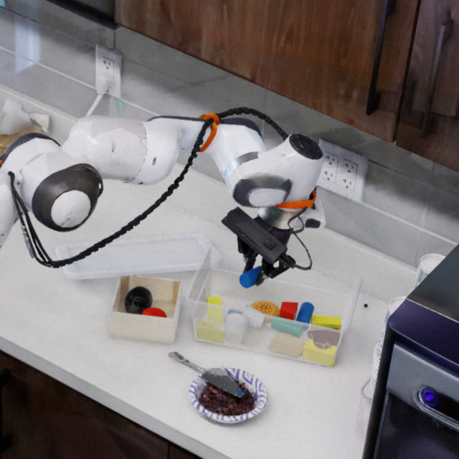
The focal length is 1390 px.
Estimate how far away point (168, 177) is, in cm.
317.2
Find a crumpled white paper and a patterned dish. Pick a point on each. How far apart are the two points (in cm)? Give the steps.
Crumpled white paper: at (18, 115), depth ≈ 321.7 cm
Patterned dish: at (237, 407), depth ≈ 264.4 cm
Gap in the image plane ≈ 80.2 cm
Depth gap = 321.7 − 264.4 = 57.3 cm
Total distance = √(gap in the image plane² + depth gap²) = √(80.2² + 57.3²) = 98.6 cm
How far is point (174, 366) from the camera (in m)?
2.751
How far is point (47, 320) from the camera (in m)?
2.827
